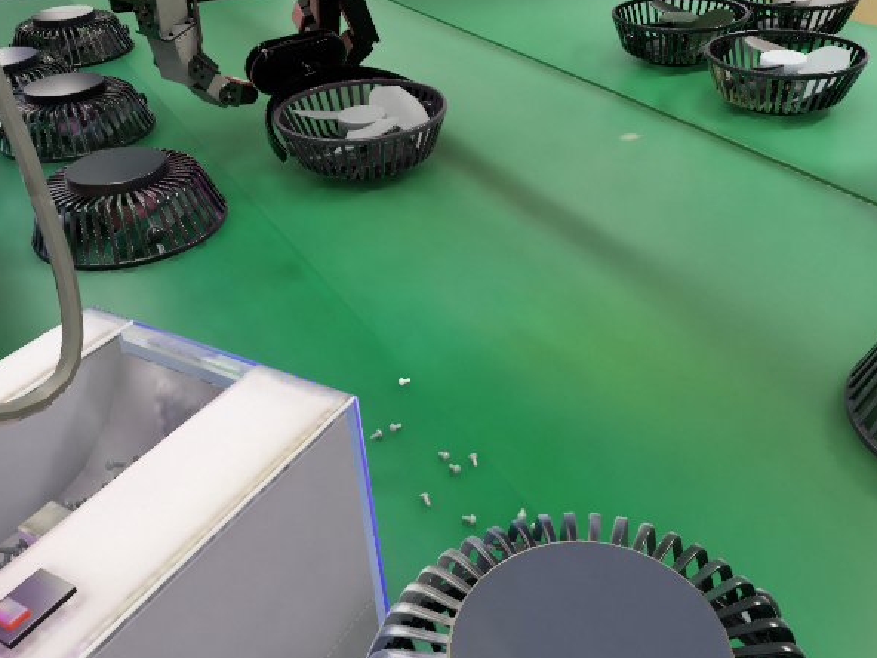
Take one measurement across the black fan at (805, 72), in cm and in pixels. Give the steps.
Actual span ≈ 12.7 cm
Endpoints: (711, 72), (860, 72)
Apparent span = 860 - 711 = 149 px
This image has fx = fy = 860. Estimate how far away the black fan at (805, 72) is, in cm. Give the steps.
Distance = focal length · actual span / apparent span = 860 · 12.7 / 149 = 73.3 cm
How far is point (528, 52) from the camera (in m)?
1.005
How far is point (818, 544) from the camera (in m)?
0.376
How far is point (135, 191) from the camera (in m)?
0.620
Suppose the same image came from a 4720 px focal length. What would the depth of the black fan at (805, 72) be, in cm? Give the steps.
Distance = focal length · actual span / apparent span = 4720 · 12.7 / 149 = 402.3 cm
